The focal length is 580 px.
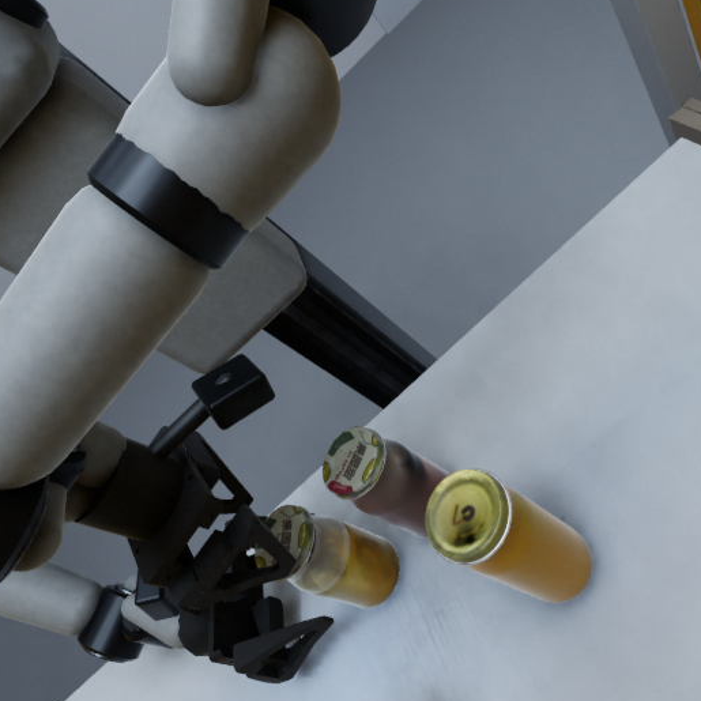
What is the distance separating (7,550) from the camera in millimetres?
247

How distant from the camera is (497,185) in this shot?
184.1 centimetres

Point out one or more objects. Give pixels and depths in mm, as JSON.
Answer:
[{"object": "small glass jar", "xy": [346, 565], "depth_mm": 474}]

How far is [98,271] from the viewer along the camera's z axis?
22.8cm

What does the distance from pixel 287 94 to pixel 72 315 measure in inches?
4.58

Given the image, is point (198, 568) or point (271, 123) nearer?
point (271, 123)

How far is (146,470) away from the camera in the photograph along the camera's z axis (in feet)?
1.222

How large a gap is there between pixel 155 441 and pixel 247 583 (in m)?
0.114

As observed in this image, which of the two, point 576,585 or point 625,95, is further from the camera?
point 625,95

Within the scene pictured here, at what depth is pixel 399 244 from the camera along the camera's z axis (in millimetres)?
2037

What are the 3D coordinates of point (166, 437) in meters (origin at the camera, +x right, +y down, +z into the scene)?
(-0.117, 0.056, 0.387)

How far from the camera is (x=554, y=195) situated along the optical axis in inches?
65.12

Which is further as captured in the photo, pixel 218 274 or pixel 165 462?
pixel 218 274

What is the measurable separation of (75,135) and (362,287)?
1.608 m

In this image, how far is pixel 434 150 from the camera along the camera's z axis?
2.172m

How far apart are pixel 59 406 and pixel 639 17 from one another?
561 mm

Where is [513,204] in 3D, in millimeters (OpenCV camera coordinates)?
(502, -446, 1749)

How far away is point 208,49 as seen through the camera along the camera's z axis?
0.679 feet
